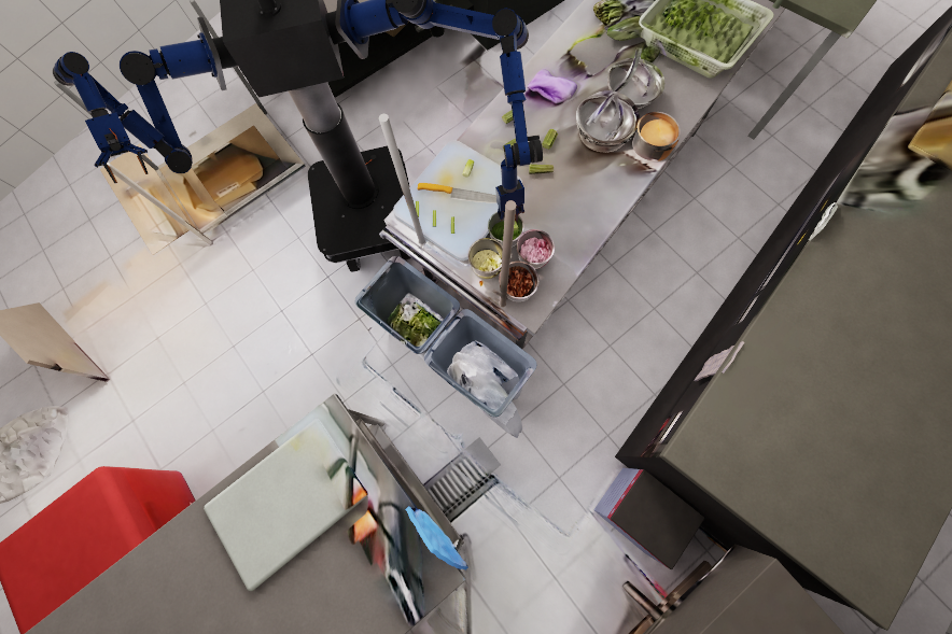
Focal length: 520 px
Input: How far into the scene is the gray waste bin at pixel x=406, y=301, counting from the camera?
[a] 135 cm
[b] 72 cm
[c] 39 cm
[d] 250 cm
Output: d
Input: Let's figure out how wide the pale rectangular slab at pixel x=255, y=539 is.
[a] 16 cm
[b] 55 cm
[c] 30 cm
Output: c
Input: Along its longest axis, how long is the pale rectangular slab at pixel x=255, y=539?
[a] 44 cm
[b] 94 cm
Output: a
Input: What's the gray bin at pixel x=478, y=343's width?
[a] 22 cm
[b] 40 cm
Output: b
Input: what depth is the gray bin at pixel x=478, y=343 at
[a] 427 cm
[b] 218 cm
Output: b
